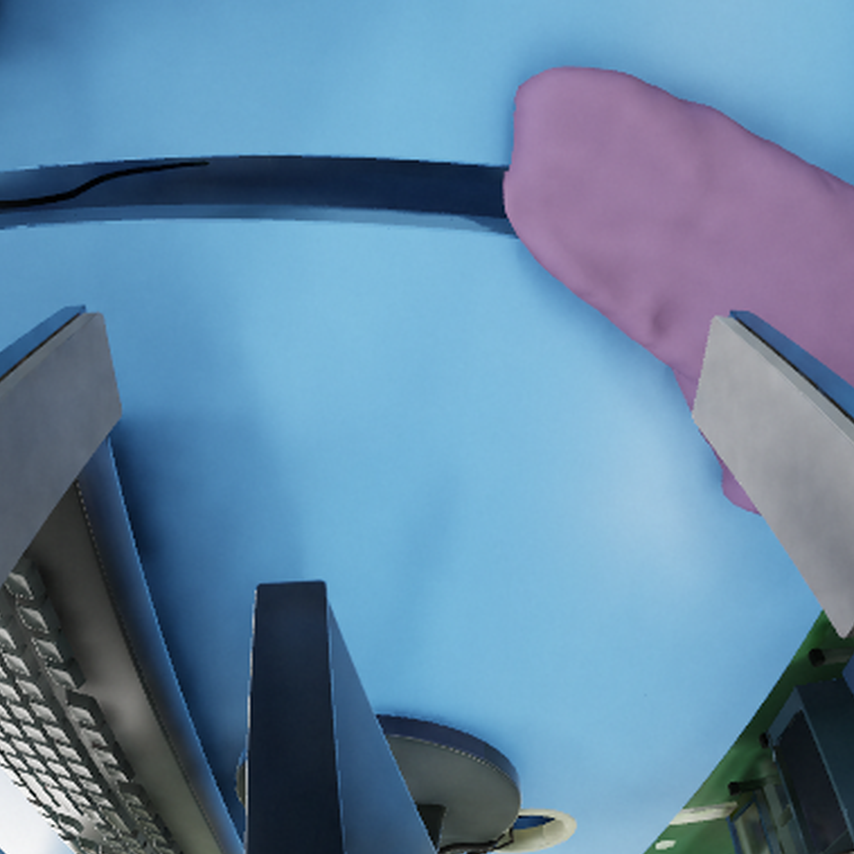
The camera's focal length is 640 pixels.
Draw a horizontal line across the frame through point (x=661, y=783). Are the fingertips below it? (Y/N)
N.
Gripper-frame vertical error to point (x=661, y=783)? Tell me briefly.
You'd move 29.5 cm down.
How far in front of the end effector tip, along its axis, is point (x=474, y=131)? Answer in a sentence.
Measured along the approach axis, the fingertips are short of point (x=474, y=131) by 9.0 cm.
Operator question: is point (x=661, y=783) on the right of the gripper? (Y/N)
Y.
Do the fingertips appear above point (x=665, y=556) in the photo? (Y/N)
Y.
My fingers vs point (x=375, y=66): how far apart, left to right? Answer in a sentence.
The arm's lateral step to align the jaws with point (x=375, y=66) is 0.9 cm to the left.
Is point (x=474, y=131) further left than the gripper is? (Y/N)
N.
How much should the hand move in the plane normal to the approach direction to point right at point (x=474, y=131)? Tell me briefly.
Go 1.7 cm to the right and 2.7 cm up.
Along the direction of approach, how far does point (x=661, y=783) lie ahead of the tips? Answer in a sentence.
For the fingertips to be even with point (x=661, y=783), the arm must advance 8.4 cm.
